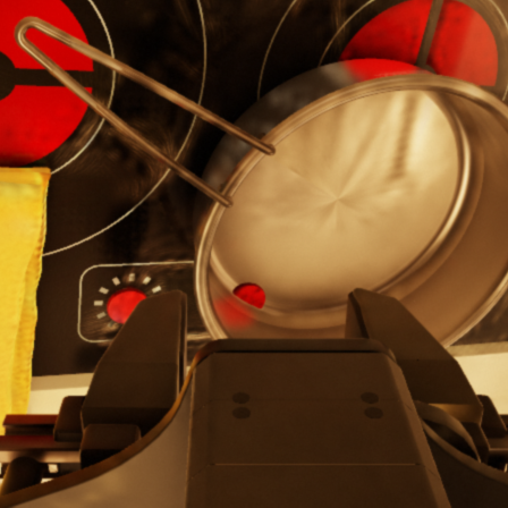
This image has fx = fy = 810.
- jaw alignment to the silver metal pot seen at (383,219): right: 3.8 cm and up: 0.0 cm
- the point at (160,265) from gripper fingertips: 5.8 cm
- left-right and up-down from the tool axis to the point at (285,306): right: 0.9 cm and down: 2.8 cm
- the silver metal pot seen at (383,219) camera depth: 24.6 cm
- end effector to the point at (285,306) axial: 6.2 cm
